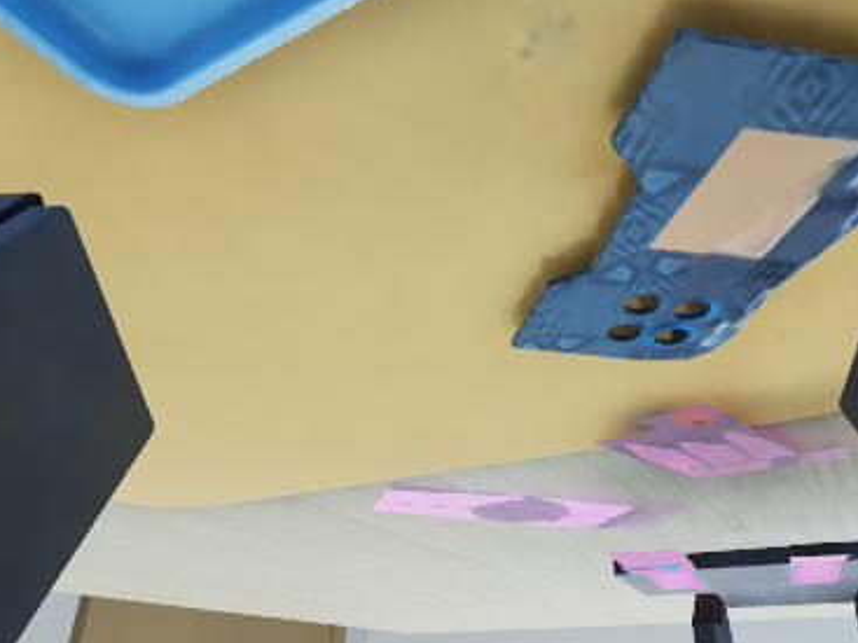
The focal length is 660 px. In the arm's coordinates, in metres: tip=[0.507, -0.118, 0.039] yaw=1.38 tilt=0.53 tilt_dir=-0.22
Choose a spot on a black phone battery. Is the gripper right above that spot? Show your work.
Black phone battery: at (838, 564)
Where the gripper would land: (489, 73)
Error right in the image: about 0.087 m
Error up in the image: about -0.116 m
Image right, in the arm's axes = (cos(yaw), sin(yaw)) = (cos(1.38), sin(1.38)) = (0.190, 0.982)
Image up, in the arm's axes = (-sin(yaw), cos(yaw)) = (-0.982, 0.190)
Move = error right * image right + error up * image up = 0.087 * (0.190, 0.982) + (-0.116) * (-0.982, 0.190) = (0.130, 0.063) m
New position = tip + move = (0.507, -0.118) + (0.130, 0.063) = (0.637, -0.055) m
Length of the move = sqrt(0.130^2 + 0.063^2) = 0.144 m
Lined up (within 0.02 m)? 0.144 >= 0.02, so no
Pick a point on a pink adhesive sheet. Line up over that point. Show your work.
Pink adhesive sheet: at (459, 499)
Where the gripper would land: (489, 73)
Error right in the image: about -0.016 m
Error up in the image: about -0.209 m
Image right, in the arm's axes = (cos(yaw), sin(yaw)) = (cos(1.38), sin(1.38)) = (0.190, 0.982)
Image up, in the arm's axes = (-sin(yaw), cos(yaw)) = (-0.982, 0.190)
Move = error right * image right + error up * image up = -0.016 * (0.190, 0.982) + (-0.209) * (-0.982, 0.190) = (0.202, -0.055) m
New position = tip + move = (0.507, -0.118) + (0.202, -0.055) = (0.709, -0.173) m
Length of the move = sqrt(0.202^2 + (-0.055)^2) = 0.209 m
Lined up already (within 0.02 m)? 0.209 >= 0.02, so no
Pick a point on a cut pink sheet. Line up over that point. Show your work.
Cut pink sheet: at (728, 454)
Where the gripper would land: (489, 73)
Error right in the image: about 0.076 m
Error up in the image: about -0.149 m
Image right, in the arm's axes = (cos(yaw), sin(yaw)) = (cos(1.38), sin(1.38)) = (0.190, 0.982)
Image up, in the arm's axes = (-sin(yaw), cos(yaw)) = (-0.982, 0.190)
Move = error right * image right + error up * image up = 0.076 * (0.190, 0.982) + (-0.149) * (-0.982, 0.190) = (0.161, 0.046) m
New position = tip + move = (0.507, -0.118) + (0.161, 0.046) = (0.668, -0.072) m
Length of the move = sqrt(0.161^2 + 0.046^2) = 0.167 m
Lined up already (within 0.02 m)? 0.167 >= 0.02, so no
